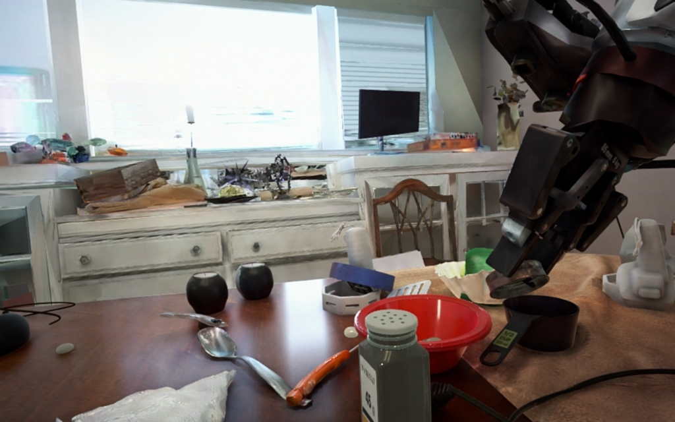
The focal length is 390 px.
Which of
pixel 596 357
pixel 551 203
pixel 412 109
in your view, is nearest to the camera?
pixel 551 203

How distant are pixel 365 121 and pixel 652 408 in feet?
6.040

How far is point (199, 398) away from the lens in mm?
347

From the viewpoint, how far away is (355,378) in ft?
1.324

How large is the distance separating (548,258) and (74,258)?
5.901 ft

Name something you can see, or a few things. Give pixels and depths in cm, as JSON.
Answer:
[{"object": "black measuring cup", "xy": [540, 317], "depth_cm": 41.3}, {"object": "grey bottle", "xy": [381, 355], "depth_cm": 27.2}, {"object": "orange handled utensil", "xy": [320, 370], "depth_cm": 38.8}, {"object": "drawer", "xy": [196, 246], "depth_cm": 170.5}, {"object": "black mouse", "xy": [20, 326], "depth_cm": 53.6}]

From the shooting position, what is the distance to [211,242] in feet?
5.756

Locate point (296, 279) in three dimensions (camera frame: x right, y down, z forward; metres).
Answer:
(-0.198, 0.337, 1.893)

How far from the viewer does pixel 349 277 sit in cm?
59.7

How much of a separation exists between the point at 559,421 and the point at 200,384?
0.323 meters

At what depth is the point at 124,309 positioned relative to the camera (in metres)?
0.662

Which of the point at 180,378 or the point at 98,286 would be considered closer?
the point at 180,378

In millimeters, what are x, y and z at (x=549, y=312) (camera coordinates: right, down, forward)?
(262, 125, 480)

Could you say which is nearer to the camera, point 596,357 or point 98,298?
point 596,357

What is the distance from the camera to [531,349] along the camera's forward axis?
0.431 metres

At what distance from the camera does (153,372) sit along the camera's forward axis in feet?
1.437

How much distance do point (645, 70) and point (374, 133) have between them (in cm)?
184.7

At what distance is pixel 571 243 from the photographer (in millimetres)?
302
